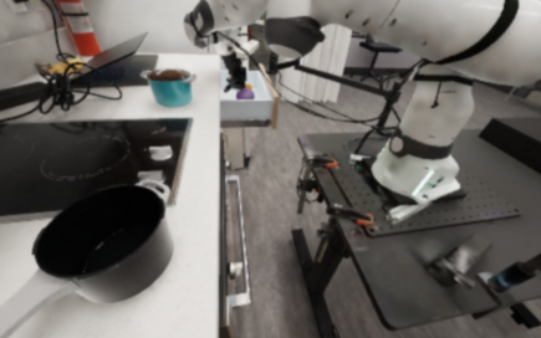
Operator: Looking at this photo, is the black pot at <122, 250> farther from the camera than the fire extinguisher at <75, 22>?
Robot: No.
Operator: Looking at this photo, is the teal pot at <182, 88> farther from the camera than the spot at <504, 41>?
Robot: Yes.
Operator: Looking at this photo, is the spot at <221, 178> farther from the camera than the spot at <271, 321>?
Robot: No.
Operator: Looking at this photo, is the spot at <447, 190> farther from the camera than the spot at <287, 62>?
Robot: No.
Operator: Looking at this photo, is the spot at <39, 83> farther from the camera than the spot at <398, 298>?
Robot: Yes.
